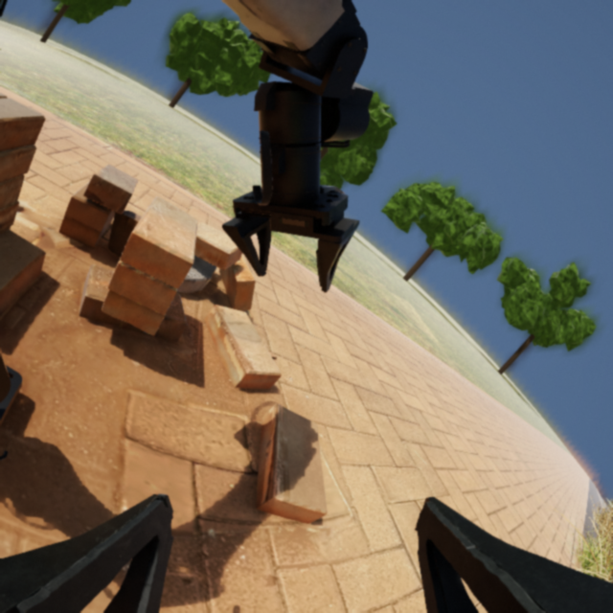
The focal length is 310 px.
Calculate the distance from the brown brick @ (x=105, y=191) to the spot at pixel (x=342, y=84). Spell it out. Five hundred twenty-eight millimetres
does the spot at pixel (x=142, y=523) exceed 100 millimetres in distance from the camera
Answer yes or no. No
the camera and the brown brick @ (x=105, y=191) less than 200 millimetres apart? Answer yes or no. No
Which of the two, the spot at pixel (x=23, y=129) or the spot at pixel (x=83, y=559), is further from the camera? The spot at pixel (x=23, y=129)
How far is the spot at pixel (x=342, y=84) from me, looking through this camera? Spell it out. Two hundred millimetres
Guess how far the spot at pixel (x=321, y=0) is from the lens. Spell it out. One hundred twenty-six millimetres
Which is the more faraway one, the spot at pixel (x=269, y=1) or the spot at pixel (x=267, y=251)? The spot at pixel (x=267, y=251)
